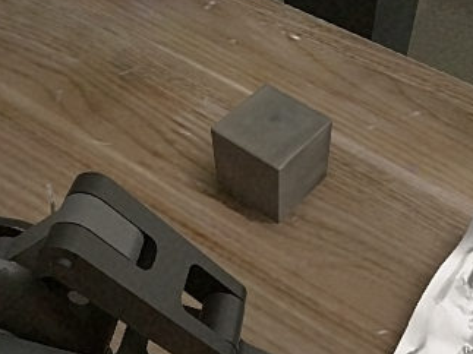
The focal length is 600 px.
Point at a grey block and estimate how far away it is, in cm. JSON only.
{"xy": [264, 170], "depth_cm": 35.0}
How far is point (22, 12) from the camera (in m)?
0.514
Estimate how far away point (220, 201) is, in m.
0.394
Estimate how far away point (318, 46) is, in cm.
48.9
